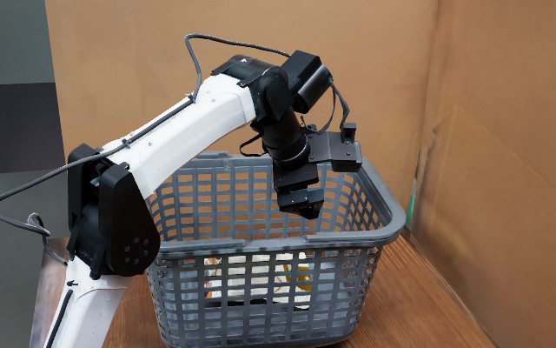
**Compute the depth of the grey plastic basket at (328, 310) in camera coordinates. Reply in plain English.**
The photo places the grey plastic basket at (328, 310) at a depth of 88.9 cm.

**does the surface at (535, 142) sit further than 50 cm away from the lens
(Y/N)**
Y.

**How much distance separates the camera from the surface at (240, 130)? Reply in plain English.**
The z-distance from the camera to the surface at (240, 130) is 111.6 cm.

**If I drew a straight line from the surface at (389, 27) to the surface at (480, 326), how long would it be? Reply in plain English.**
From the surface at (389, 27) to the surface at (480, 326) it is 61.4 cm.

**Tell me the distance from the viewpoint to the surface at (488, 134). Reply in plain English.**
The distance between the camera and the surface at (488, 134) comes out to 95.4 cm.

**What's the camera depth reading for the surface at (313, 308)? Reply in plain English.**
From the lens, the surface at (313, 308) is about 88.0 cm away.

**Find the distance between the grey plastic basket at (328, 310) and the surface at (240, 130). Reply in plain English.**
Measured point to point, the grey plastic basket at (328, 310) and the surface at (240, 130) are 42.2 cm apart.

**how far away is the surface at (313, 308) from the surface at (488, 134)
Reply in plain English.**
In the real scene, the surface at (488, 134) and the surface at (313, 308) are separated by 43.8 cm, point to point.

